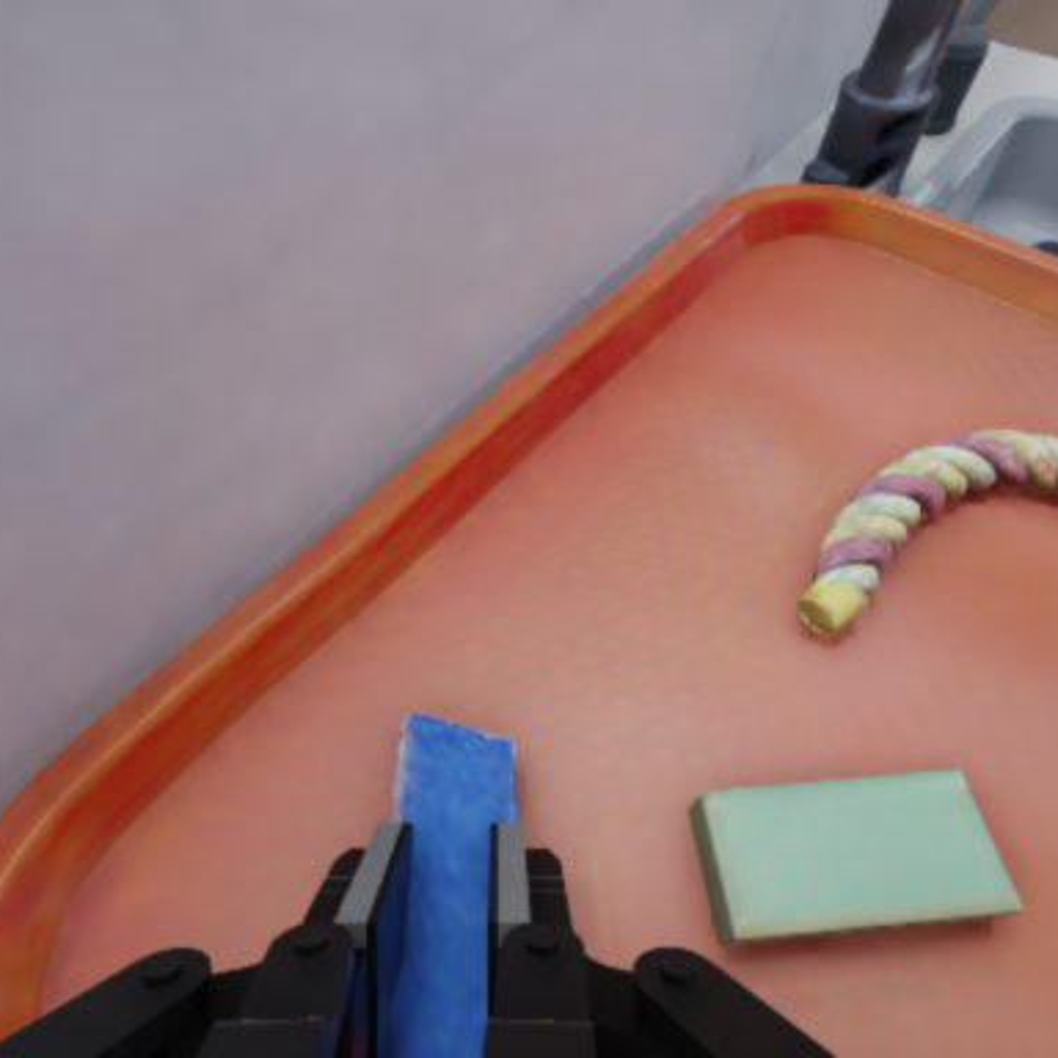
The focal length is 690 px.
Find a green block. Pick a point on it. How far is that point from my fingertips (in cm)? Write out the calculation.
Where the fingertips would meet: at (449, 886), depth ~ 13.6 cm
Green block: at (949, 866), depth ~ 14.5 cm
Ahead = object depth - fingertip depth = 14.5 - 13.6 = 0.9 cm
Right of the fingertips ~ 10.4 cm
Down from the fingertips ~ 0.0 cm
Straight-line distance = sqrt(ahead**2 + right**2 + down**2) = sqrt(0.9**2 + 10.4**2 + 0.0**2) = 10.4 cm
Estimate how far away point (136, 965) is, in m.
0.095
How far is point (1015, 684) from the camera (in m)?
0.184
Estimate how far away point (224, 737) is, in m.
0.175
